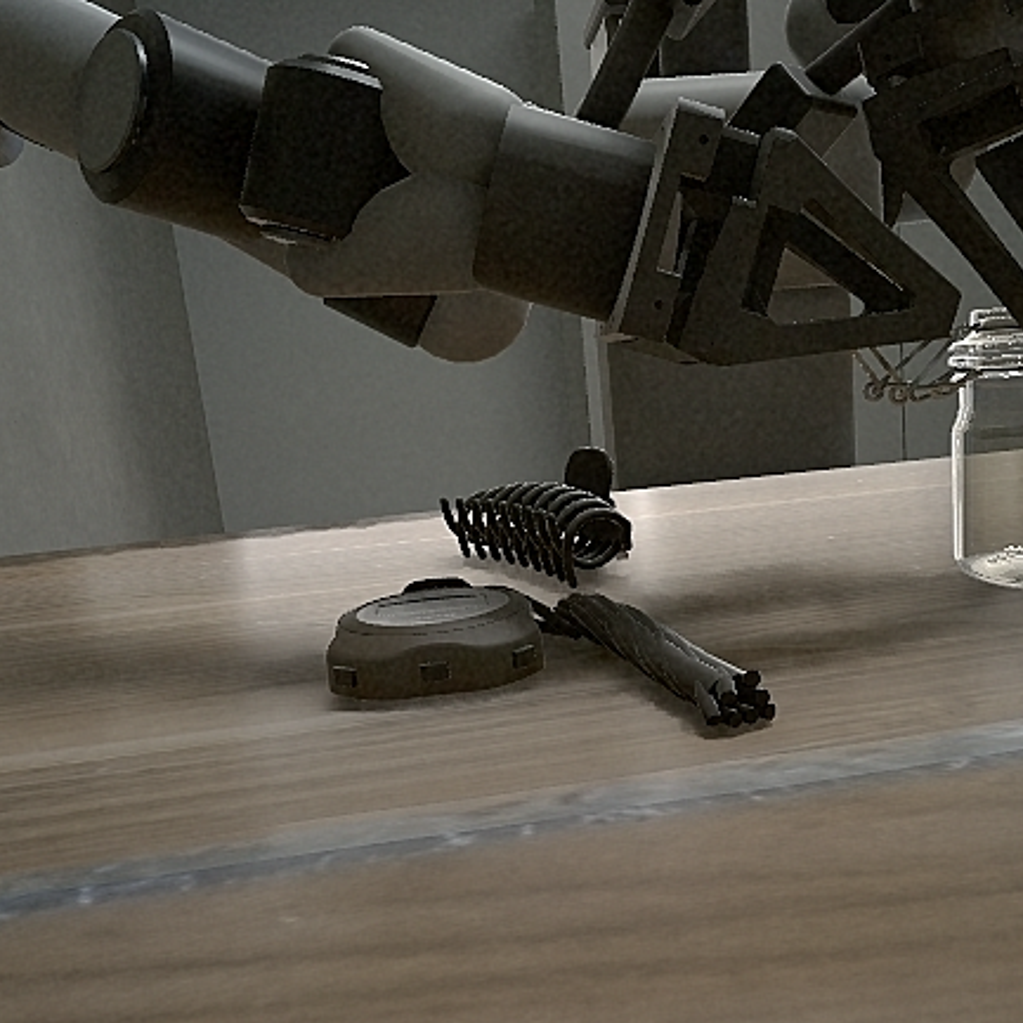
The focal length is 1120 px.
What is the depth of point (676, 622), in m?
0.36
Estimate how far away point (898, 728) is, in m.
0.25
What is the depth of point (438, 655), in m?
0.30
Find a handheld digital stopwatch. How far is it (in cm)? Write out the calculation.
Pixel: (372, 646)
Edge pixels: (326, 654), (538, 630)
Size in the image = sqrt((538 - 326)**2 + (654 - 630)**2) = 213 px
Real size ~ 5.8 cm
Depth = focal length * real size / size in the image = 1120 * 5.8 / 213 = 30.5 cm
